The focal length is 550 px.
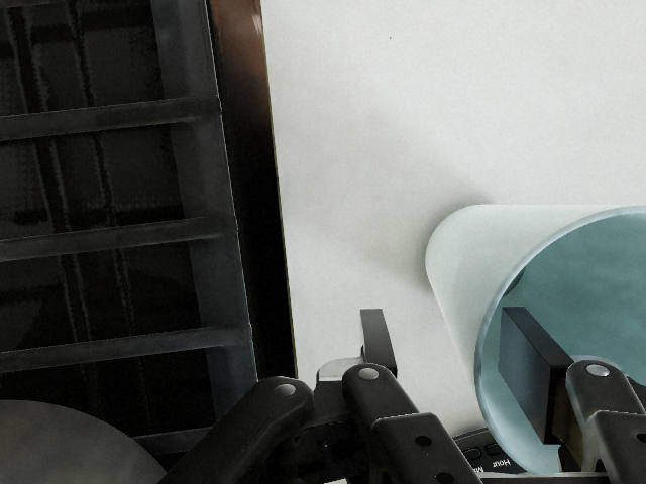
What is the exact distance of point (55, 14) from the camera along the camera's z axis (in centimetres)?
25.6

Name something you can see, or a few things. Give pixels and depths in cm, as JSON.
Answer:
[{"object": "stove grate", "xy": [177, 44], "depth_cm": 22.5}]

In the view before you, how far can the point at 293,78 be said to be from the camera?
0.260 m

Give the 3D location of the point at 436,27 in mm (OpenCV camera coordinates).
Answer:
(54, -102, 260)

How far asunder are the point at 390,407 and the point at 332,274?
0.175m

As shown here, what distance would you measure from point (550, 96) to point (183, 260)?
20.0 centimetres

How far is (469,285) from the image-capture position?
178 mm

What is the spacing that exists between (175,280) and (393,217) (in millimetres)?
115

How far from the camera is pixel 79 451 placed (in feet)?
0.703

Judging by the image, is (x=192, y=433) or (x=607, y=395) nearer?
(x=607, y=395)

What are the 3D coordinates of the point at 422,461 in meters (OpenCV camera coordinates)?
(0.016, 0.035, 0.086)

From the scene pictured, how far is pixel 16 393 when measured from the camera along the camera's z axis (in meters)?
0.312

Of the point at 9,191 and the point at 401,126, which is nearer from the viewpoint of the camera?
the point at 401,126

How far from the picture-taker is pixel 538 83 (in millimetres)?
268

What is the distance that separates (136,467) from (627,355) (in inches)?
8.00

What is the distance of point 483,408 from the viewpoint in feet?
0.521

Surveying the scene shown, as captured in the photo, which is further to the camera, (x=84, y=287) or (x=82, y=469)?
(x=84, y=287)

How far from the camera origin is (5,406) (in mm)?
230
